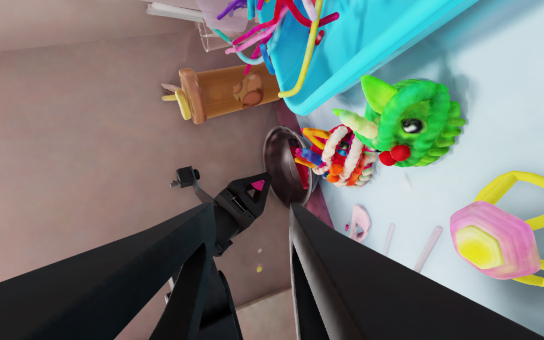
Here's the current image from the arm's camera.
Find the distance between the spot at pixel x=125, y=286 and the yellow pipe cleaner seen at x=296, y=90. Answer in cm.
28.8 cm.
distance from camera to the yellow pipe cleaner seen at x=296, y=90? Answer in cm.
30.4 cm.
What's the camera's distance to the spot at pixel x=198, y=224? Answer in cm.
7.5 cm.
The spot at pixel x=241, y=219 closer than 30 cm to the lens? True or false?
False.
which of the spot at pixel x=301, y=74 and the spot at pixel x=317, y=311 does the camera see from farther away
The spot at pixel x=301, y=74.
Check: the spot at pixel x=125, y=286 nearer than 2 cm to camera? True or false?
False.
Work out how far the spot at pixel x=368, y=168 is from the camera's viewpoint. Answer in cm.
31.1 cm.
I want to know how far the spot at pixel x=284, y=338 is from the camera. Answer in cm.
52.3 cm.
